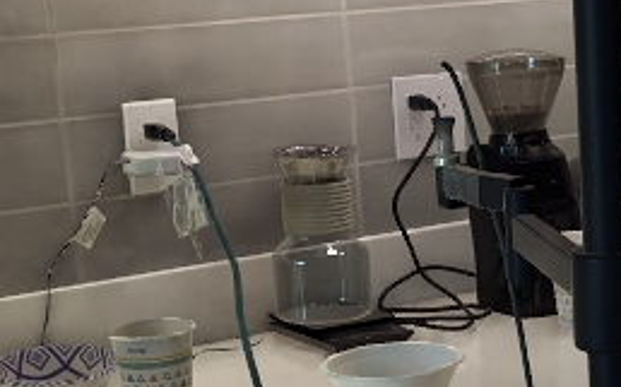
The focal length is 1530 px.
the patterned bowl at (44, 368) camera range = 6 feet
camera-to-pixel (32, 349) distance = 6 feet
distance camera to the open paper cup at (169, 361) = 5 feet
